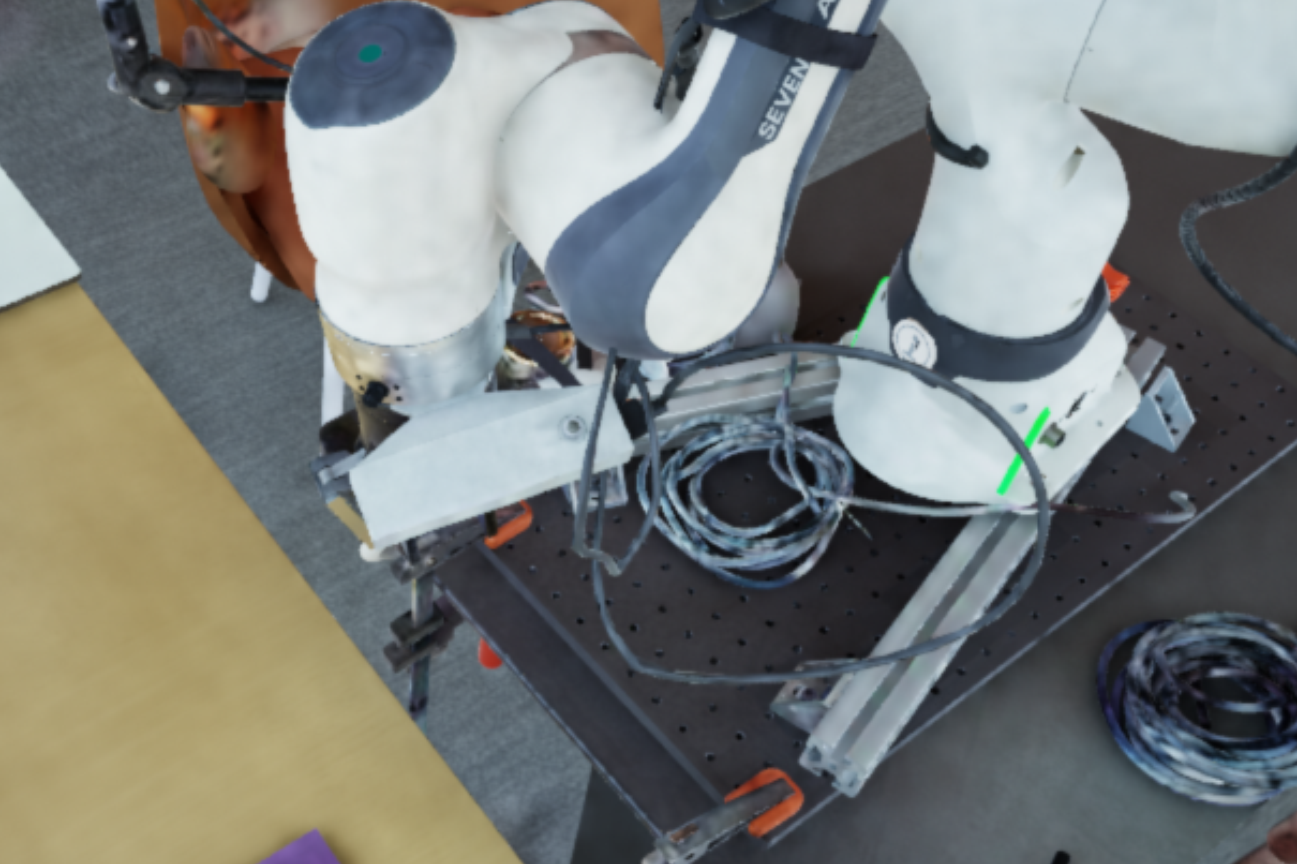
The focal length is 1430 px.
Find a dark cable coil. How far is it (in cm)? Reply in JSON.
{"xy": [1171, 757], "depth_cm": 90.1}
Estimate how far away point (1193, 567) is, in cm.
102.3
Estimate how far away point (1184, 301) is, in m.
1.196
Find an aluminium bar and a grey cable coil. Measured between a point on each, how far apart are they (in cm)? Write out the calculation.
Aluminium bar: at (841, 730), depth ~ 86.3 cm
Grey cable coil: at (807, 534), depth ~ 99.2 cm
Offset across the image ~ 11.7 cm
Depth offset = 99.2 - 86.3 = 12.9 cm
Straight-line distance = sqrt(offset across the image**2 + depth offset**2) = sqrt(11.7**2 + 12.9**2) = 17.4 cm
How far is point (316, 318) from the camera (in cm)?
230.6
